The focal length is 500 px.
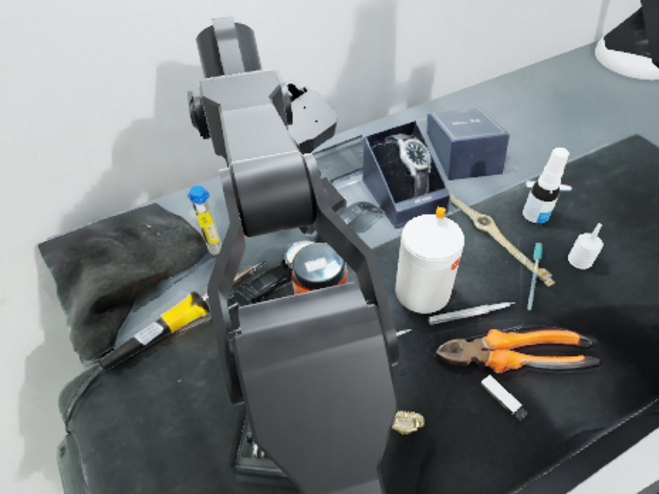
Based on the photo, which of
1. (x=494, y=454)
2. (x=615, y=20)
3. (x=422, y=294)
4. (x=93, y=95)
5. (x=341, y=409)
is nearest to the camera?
(x=341, y=409)

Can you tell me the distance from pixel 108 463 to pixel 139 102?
0.410 m

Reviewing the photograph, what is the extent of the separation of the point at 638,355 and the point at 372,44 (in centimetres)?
53.4

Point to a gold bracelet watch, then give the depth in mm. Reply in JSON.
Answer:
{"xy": [486, 222], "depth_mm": 644}

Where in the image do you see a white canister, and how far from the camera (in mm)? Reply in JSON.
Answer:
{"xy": [428, 288], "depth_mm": 527}

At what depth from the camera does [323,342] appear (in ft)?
0.724

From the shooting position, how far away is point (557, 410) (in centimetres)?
47.9

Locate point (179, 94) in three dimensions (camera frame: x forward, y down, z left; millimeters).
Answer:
(641, -188, 186)

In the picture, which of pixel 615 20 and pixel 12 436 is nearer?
pixel 12 436

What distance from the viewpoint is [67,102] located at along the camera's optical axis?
582 millimetres

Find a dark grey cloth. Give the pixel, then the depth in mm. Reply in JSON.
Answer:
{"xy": [94, 277], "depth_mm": 563}

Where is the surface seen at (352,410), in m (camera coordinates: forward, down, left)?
(0.222, 0.075, -0.011)

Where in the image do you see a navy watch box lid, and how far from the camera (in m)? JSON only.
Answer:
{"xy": [466, 151], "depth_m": 0.695}

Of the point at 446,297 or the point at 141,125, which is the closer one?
the point at 446,297

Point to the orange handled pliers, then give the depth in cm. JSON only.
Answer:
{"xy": [482, 351], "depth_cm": 51.4}

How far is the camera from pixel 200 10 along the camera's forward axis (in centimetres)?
59.0

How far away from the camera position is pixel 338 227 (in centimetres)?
24.8

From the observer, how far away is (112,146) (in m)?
0.641

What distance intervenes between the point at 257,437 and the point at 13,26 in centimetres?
50.4

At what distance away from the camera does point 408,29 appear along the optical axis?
74.9cm

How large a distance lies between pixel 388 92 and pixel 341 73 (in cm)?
10.3

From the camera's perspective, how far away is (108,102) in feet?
1.983

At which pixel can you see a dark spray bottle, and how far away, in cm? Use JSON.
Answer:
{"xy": [537, 196], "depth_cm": 62.1}
